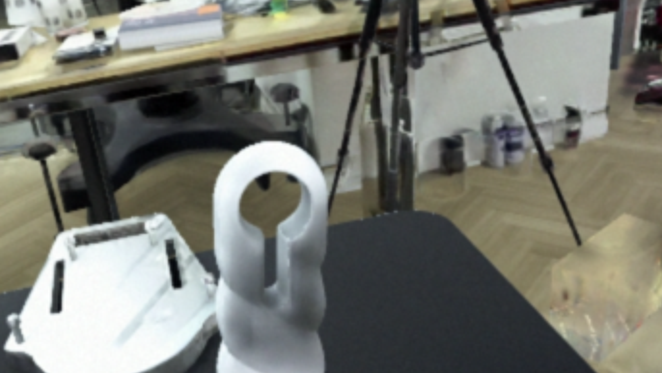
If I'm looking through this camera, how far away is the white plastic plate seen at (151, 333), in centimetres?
64.4 cm
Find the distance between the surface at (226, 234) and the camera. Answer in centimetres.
14.1 cm
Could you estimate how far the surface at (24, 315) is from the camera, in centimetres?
68.3 cm
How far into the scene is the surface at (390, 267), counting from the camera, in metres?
0.749 m
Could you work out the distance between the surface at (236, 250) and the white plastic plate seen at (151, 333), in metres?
0.531 m
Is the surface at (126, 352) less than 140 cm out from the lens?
Yes
